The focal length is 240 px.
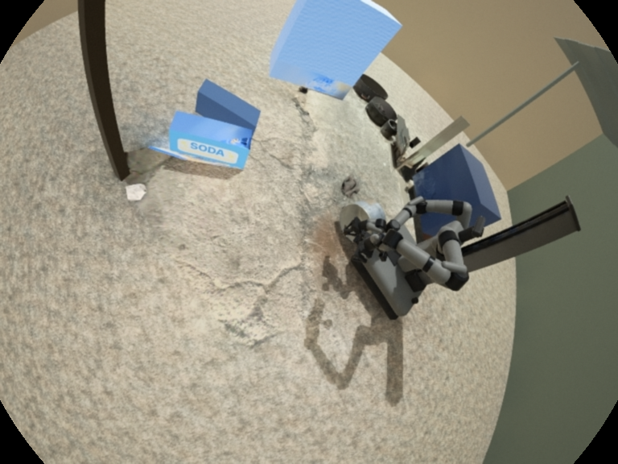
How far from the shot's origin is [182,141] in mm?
1147

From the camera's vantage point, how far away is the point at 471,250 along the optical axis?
3.300 feet

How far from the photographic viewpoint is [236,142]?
1205 mm

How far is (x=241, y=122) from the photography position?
131.6 cm

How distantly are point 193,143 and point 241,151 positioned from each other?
277 millimetres

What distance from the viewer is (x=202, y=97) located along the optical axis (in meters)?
1.253

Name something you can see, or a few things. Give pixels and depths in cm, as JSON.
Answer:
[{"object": "light blue box", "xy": [190, 138], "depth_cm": 112.8}, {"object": "grey brown rag", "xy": [352, 184], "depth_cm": 169.1}, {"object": "dark round container", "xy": [379, 115], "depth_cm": 211.3}]

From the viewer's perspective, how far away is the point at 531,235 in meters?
0.732

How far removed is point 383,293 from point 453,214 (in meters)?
0.605

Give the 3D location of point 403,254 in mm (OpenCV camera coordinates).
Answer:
(335, 78, 813)

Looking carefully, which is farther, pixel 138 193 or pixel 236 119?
pixel 236 119

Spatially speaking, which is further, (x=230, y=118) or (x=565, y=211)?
(x=230, y=118)

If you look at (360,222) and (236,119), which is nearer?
(360,222)

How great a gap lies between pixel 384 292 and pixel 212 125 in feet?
4.457

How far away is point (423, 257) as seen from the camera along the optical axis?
30.45 inches

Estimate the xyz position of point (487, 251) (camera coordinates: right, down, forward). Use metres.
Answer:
(0.848, 0.094, 0.934)

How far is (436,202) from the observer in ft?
3.970

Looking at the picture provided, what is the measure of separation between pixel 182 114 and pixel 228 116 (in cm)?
29.6
